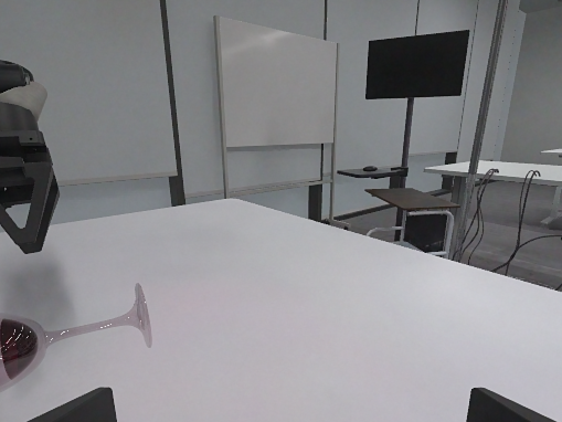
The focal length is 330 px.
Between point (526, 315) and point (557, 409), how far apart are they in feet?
0.564

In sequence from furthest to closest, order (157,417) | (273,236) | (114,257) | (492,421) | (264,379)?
(273,236)
(114,257)
(264,379)
(157,417)
(492,421)

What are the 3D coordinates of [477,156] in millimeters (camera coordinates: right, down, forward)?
(1043, -280, 1740)

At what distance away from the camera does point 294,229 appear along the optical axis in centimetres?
81.7

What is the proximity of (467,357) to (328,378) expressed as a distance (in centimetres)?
15.8

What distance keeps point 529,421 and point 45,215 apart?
1.438ft

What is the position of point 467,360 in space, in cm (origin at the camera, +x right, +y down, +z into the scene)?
(20.0, 16.2, 33.9)

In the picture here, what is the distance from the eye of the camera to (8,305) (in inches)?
18.59

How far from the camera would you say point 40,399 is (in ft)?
0.989

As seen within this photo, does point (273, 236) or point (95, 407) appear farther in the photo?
point (273, 236)

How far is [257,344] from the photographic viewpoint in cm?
37.4

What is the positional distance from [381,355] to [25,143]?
16.37 inches

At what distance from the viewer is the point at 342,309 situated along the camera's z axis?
1.457 feet

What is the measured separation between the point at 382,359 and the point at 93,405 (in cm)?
33.2

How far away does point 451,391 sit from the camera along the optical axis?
298 mm

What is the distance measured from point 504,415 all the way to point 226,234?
0.735 meters

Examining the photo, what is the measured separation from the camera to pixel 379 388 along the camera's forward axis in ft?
0.998

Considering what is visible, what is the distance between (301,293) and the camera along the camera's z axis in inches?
19.39

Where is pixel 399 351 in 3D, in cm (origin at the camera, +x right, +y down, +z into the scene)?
(13.2, 15.8, 35.6)

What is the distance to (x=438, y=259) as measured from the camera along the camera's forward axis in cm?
61.6

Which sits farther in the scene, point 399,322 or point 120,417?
point 399,322

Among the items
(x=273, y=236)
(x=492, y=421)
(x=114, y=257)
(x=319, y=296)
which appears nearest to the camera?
(x=492, y=421)
